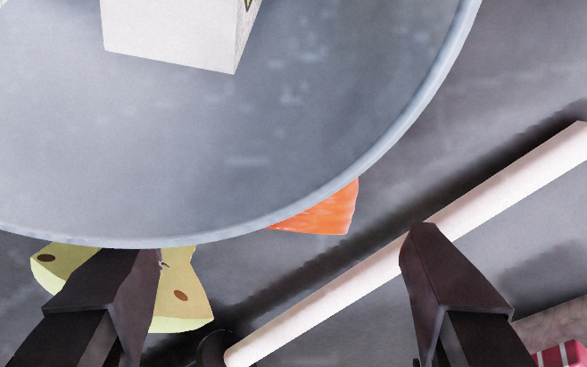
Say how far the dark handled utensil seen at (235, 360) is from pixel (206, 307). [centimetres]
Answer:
4.7 centimetres
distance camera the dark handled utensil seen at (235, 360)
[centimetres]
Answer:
20.9 centimetres
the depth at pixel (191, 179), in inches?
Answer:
4.8 inches
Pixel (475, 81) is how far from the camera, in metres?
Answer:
0.145 metres
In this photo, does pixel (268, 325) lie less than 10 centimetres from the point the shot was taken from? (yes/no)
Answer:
No
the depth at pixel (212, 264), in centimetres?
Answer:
20.2 centimetres
